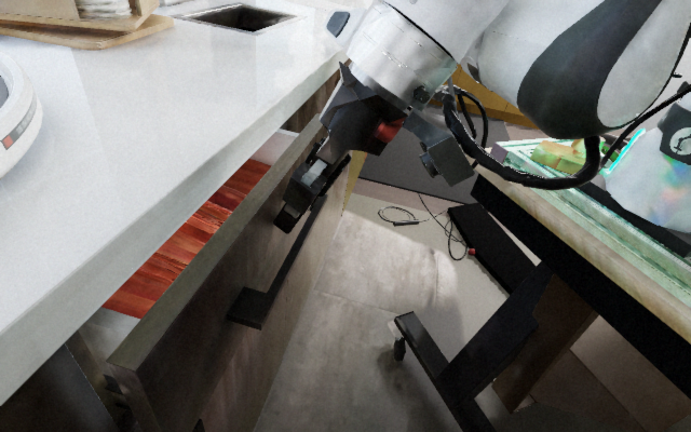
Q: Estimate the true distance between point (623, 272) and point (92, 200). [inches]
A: 24.6
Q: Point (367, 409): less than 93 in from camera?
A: Yes
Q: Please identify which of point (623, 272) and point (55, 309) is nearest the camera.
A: point (55, 309)
